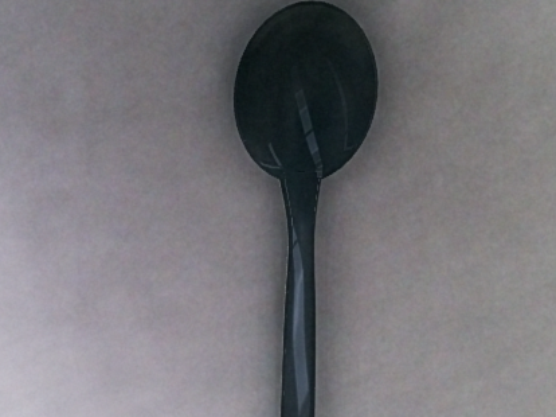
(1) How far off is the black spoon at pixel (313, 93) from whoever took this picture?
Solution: 17.6 cm
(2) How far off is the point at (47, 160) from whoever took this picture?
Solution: 17.7 cm
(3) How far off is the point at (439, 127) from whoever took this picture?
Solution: 18.2 cm
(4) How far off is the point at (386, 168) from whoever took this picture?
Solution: 18.3 cm
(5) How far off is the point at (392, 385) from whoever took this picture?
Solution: 19.4 cm
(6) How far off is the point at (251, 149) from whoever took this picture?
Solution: 17.4 cm
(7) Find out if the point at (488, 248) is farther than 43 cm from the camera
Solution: No
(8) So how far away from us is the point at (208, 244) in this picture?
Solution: 18.3 cm
